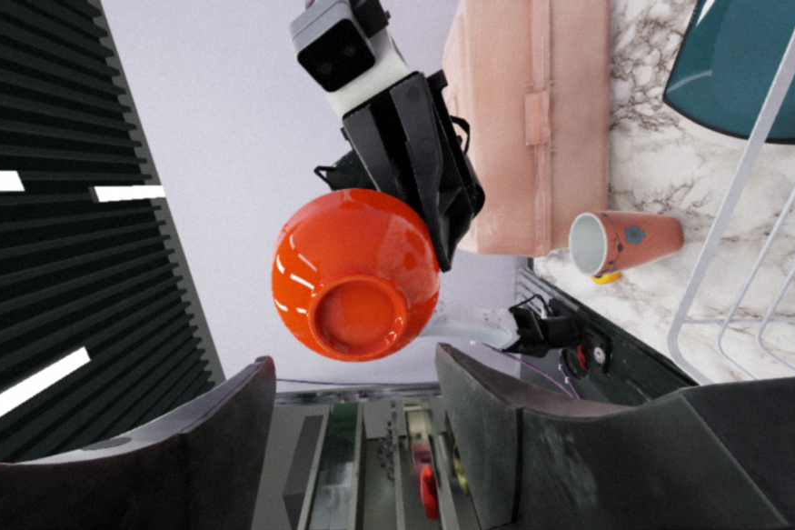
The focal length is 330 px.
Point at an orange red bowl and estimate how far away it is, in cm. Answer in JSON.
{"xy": [331, 288], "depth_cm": 16.2}
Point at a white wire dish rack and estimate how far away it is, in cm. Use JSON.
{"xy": [717, 228], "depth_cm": 24.9}
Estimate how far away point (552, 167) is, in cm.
52.0
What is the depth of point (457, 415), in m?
0.123
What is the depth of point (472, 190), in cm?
25.2
